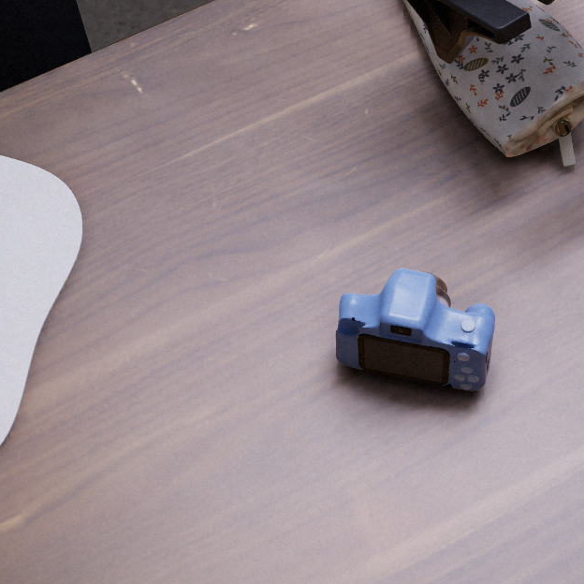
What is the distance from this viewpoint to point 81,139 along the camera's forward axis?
80.8cm

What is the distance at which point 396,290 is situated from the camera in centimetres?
66.3

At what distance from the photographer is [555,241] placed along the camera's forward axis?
0.742 meters

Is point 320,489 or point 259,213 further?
point 259,213

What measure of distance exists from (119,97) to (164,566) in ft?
1.031

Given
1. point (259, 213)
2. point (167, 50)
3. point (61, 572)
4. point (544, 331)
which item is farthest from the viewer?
point (167, 50)

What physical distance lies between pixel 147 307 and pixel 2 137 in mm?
163

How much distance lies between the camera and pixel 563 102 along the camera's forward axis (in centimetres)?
74.6

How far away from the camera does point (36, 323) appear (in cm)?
73.6

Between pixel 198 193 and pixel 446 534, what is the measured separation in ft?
0.847

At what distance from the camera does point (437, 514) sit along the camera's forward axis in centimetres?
66.1

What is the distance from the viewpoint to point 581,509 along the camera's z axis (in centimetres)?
65.7

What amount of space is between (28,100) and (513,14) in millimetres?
324

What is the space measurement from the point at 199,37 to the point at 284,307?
21.5 cm

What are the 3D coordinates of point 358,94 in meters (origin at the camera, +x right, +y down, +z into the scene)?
(0.042, -0.123, 0.810)

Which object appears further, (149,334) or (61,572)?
(149,334)

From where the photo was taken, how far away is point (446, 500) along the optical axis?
665 millimetres

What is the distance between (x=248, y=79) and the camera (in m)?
0.824

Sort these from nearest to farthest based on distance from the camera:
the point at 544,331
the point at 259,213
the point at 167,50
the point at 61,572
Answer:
1. the point at 61,572
2. the point at 544,331
3. the point at 259,213
4. the point at 167,50

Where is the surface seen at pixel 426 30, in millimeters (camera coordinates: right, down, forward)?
(84, -164, 813)

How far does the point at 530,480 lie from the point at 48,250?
307mm

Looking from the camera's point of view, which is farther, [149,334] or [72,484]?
[149,334]

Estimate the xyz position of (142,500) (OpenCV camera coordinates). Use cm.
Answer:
(-7.8, 10.9, 67.8)
